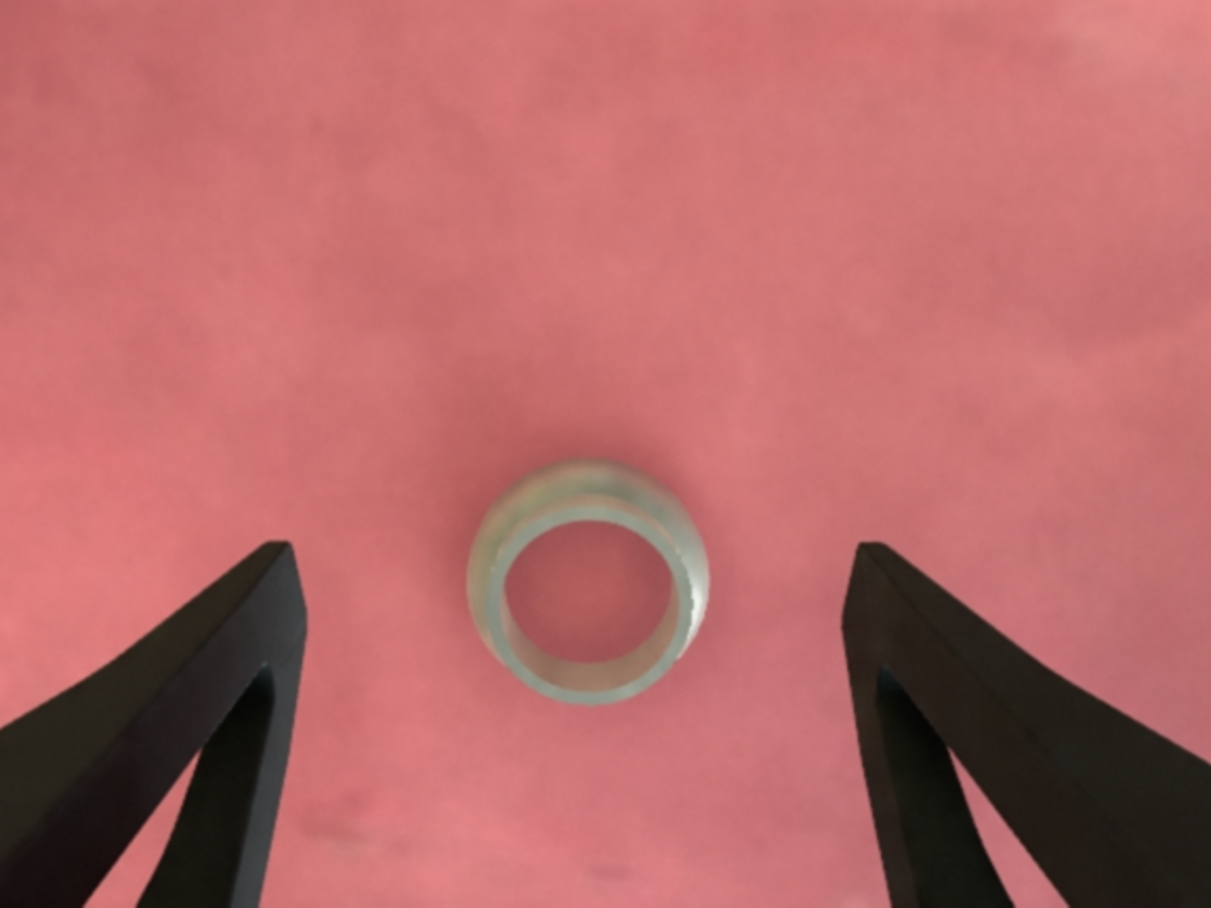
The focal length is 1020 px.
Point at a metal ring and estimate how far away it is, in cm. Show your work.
Location: (587, 480)
Endpoints: (502, 493), (672, 664)
Apparent size = √((672 − 502)² + (664 − 493)²) = 241 px
Actual size ≈ 3.6 cm
Depth = focal length × actual size / apparent size = 1020 × 3.6 / 241 = 15.2 cm
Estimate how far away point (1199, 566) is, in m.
0.17
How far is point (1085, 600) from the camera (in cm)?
16.7
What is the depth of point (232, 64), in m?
0.15
